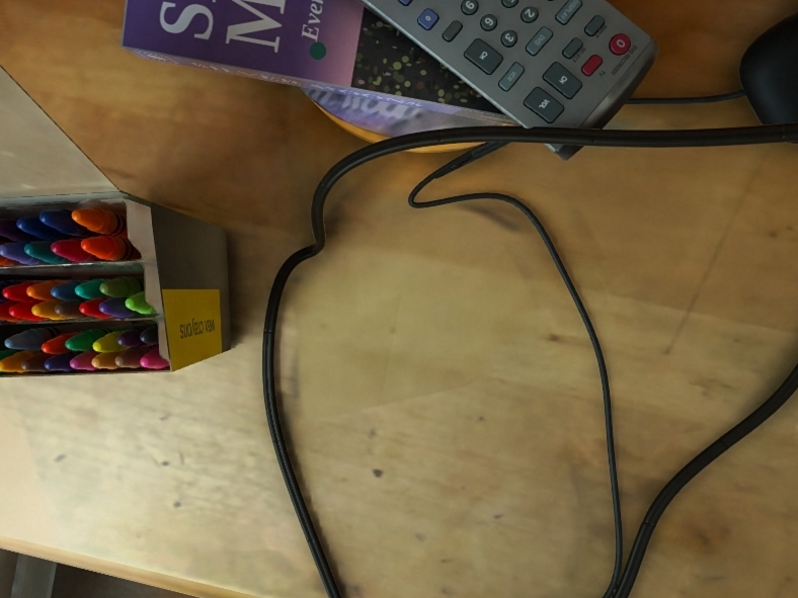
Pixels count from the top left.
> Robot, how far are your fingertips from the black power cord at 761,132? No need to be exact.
18 centimeters
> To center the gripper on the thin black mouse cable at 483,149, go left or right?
right
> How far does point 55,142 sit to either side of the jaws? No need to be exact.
7 centimeters left
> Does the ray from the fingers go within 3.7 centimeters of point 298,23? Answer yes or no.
no
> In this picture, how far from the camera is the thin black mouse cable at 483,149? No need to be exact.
27 centimeters
